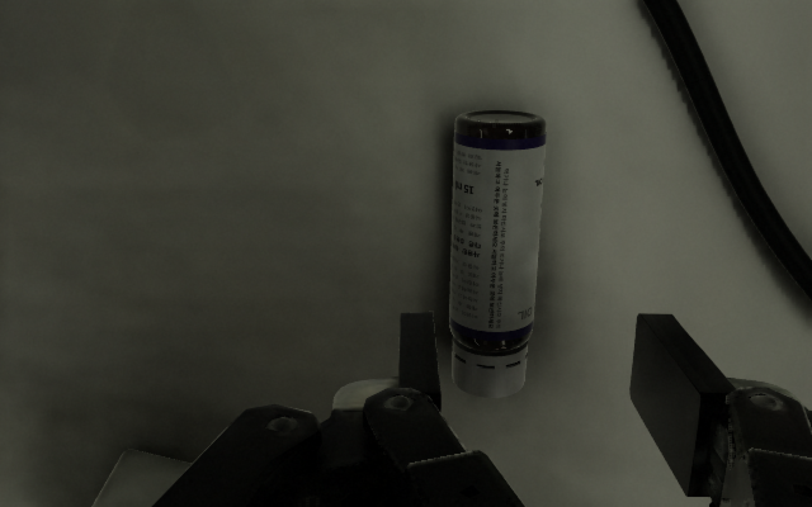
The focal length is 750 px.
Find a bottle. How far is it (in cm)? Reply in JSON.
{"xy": [506, 289], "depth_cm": 19.8}
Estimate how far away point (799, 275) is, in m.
0.212
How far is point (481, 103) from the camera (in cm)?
20.5
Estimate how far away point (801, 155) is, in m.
0.212
